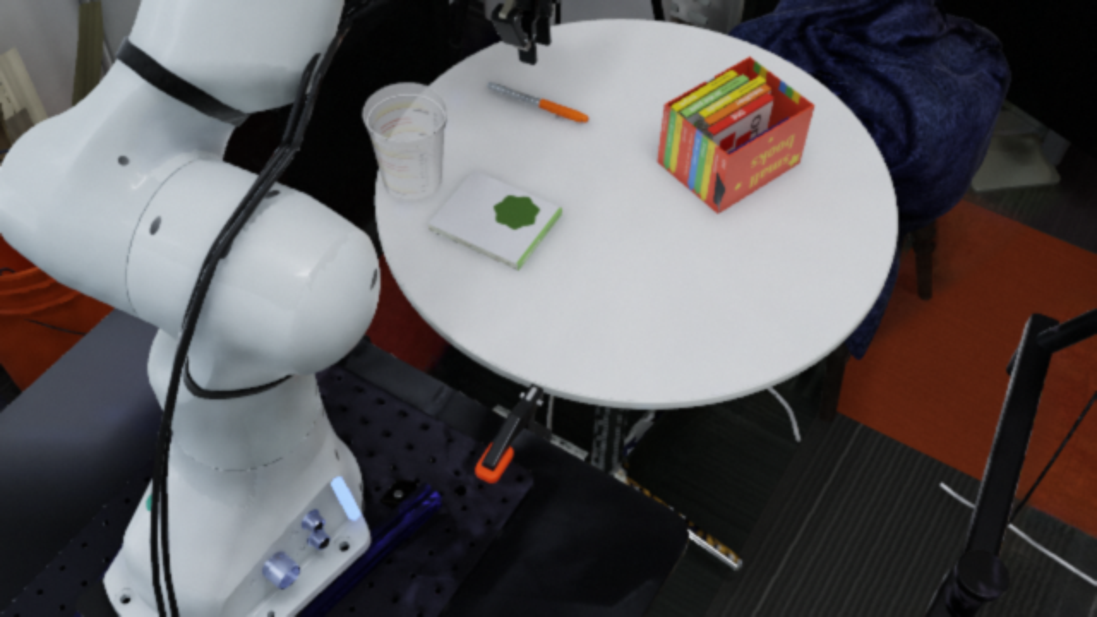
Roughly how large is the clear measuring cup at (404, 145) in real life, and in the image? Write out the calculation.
True size ≈ 13.4 cm
Opposite edges: (404, 82), (404, 201)
Size in pixels = 201 − 82 = 119 px
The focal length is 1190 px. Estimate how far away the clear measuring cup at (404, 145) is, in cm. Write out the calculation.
Depth = focal length × true size ÷ size in pixels = 1190 × 13.4 ÷ 119 = 134.0 cm
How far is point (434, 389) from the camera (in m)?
1.136
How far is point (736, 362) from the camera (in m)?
1.234
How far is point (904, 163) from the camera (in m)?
1.585
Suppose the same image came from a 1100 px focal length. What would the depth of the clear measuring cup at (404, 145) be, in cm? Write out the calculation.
Depth = focal length × true size ÷ size in pixels = 1100 × 13.4 ÷ 119 = 123.9 cm
